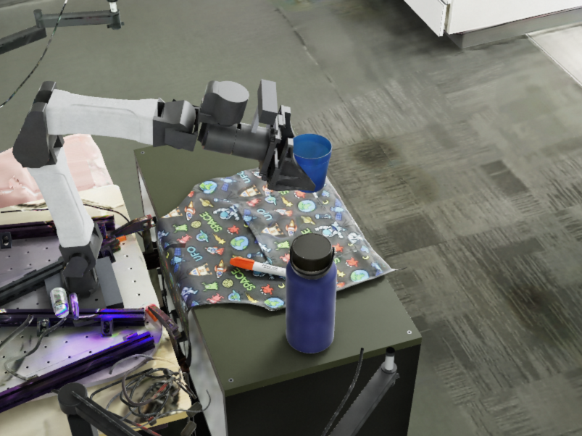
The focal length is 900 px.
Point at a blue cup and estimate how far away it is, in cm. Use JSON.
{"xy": [315, 146], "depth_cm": 158.6}
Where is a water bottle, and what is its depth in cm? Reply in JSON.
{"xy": [316, 327], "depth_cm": 162.7}
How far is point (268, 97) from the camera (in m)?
1.472
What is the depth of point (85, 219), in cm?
169.7
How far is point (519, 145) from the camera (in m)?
3.330
